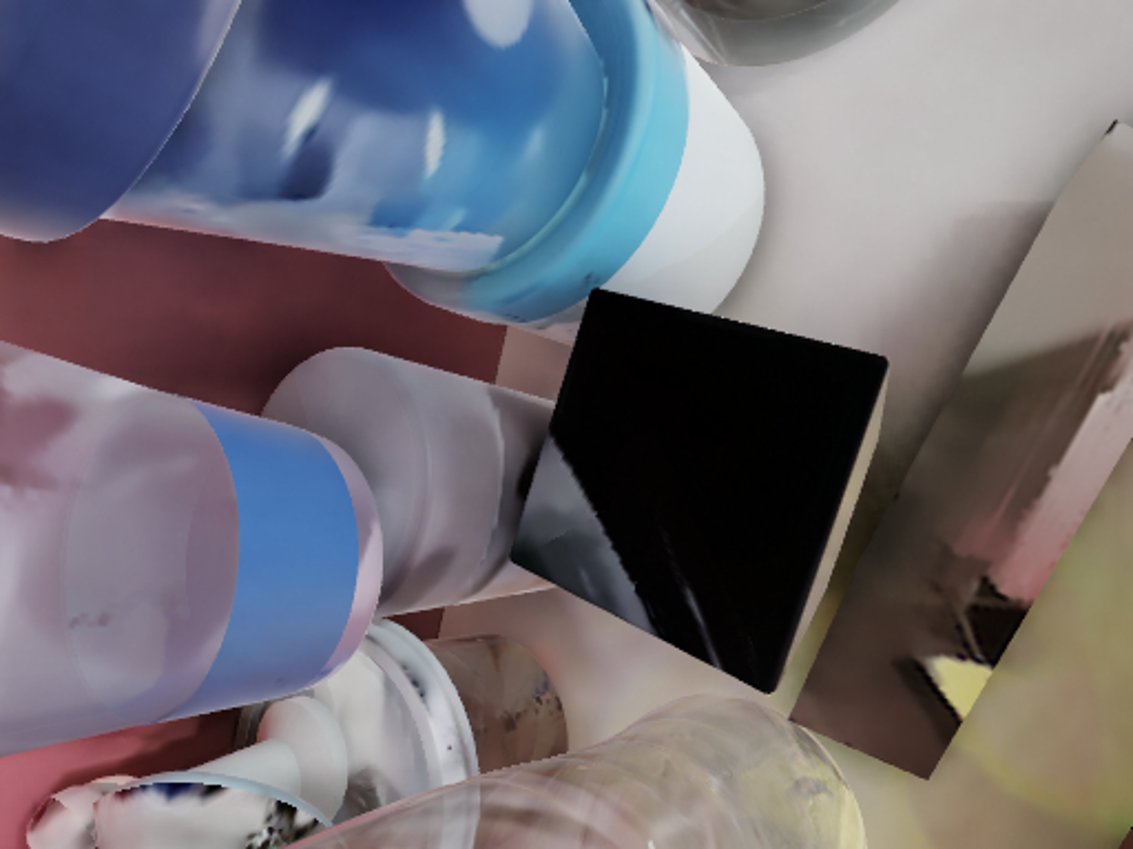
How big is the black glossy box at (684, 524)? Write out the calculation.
Actual size ≈ 6.5 cm
Opposite edges: (651, 634), (747, 323)
Size in the image = √((747 - 651)² + (634 - 323)²) = 325 px
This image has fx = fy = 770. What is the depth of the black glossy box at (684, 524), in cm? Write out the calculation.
Distance = focal length · actual size / size in the image = 770 · 6.5 / 325 = 15.4 cm
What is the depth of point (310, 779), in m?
0.194
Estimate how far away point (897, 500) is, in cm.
18.3
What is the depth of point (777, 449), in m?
0.144
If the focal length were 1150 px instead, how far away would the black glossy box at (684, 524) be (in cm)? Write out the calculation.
Distance = focal length · actual size / size in the image = 1150 · 6.5 / 325 = 23.0 cm
